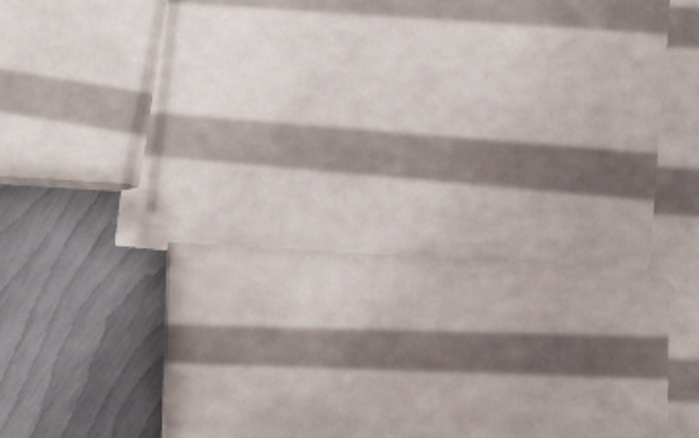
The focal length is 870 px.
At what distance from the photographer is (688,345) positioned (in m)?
0.14

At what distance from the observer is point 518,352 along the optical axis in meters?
0.14

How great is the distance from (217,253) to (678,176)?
0.07 meters

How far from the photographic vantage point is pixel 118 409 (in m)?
0.15

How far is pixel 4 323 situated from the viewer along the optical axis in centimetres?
15.0

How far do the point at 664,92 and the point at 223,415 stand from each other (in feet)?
0.29

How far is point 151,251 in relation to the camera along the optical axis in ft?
0.49

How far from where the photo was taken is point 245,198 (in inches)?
5.71

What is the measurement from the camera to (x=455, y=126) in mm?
144

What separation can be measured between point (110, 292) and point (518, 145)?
0.241 ft

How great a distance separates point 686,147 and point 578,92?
1.9cm

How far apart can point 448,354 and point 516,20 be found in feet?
0.18

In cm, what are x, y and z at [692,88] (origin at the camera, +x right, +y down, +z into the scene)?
(5.4, -2.0, 14.3)

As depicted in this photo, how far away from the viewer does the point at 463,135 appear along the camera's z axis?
144 mm

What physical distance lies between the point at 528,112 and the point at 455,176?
0.61 inches

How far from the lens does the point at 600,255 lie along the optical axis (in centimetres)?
14.1

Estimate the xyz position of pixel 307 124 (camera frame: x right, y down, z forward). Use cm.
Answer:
(-0.7, -1.6, 14.6)

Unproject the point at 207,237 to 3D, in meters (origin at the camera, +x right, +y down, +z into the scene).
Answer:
(-0.024, 0.003, 0.146)
